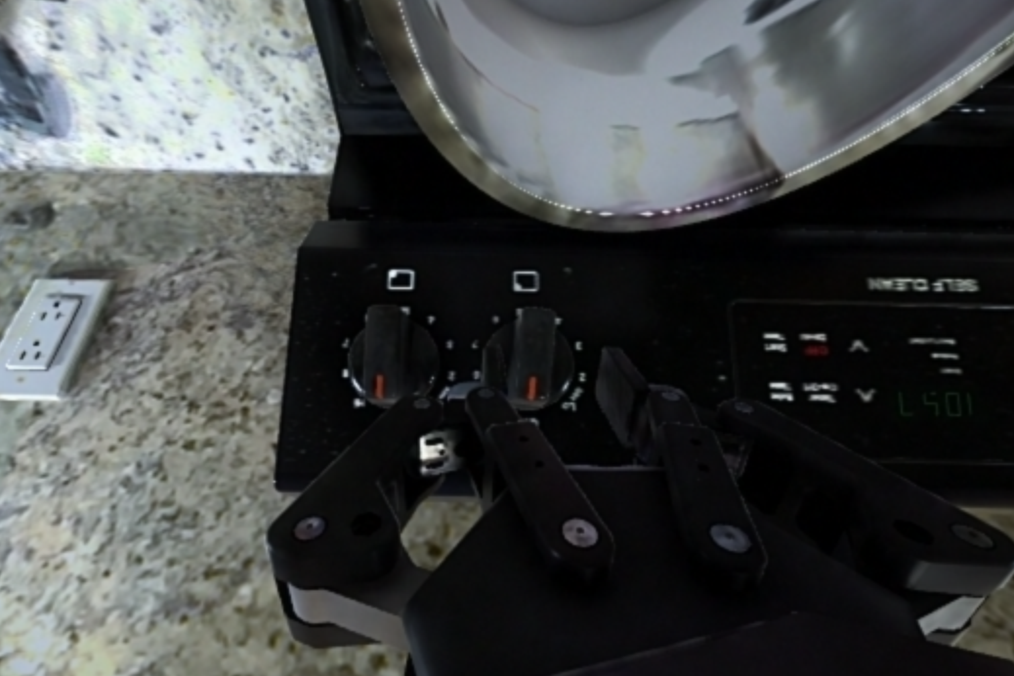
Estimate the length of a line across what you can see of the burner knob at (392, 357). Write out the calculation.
True size ≈ 5.0 cm
Edges: (353, 340), (437, 378)
Apparent size = √((437 − 353)² + (378 − 340)²) = 92 px
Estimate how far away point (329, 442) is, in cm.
23.0
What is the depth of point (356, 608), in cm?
7.4
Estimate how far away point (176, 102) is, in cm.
38.1
